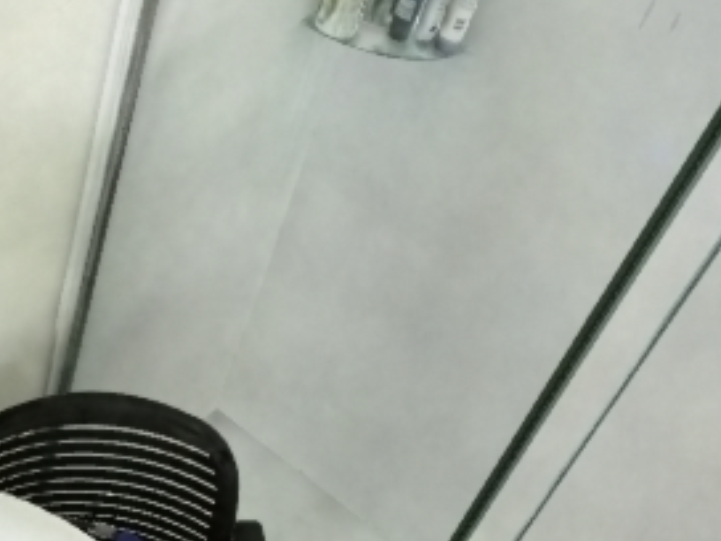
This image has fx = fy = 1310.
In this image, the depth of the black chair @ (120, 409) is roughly 6.6 ft.
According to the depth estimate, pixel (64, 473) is 6.7 ft from the camera.
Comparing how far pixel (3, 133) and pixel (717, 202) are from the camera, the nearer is pixel (3, 133).
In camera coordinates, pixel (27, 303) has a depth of 6.8 ft.
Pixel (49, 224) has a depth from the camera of 6.5 ft.
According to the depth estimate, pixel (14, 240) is 6.3 ft from the camera.
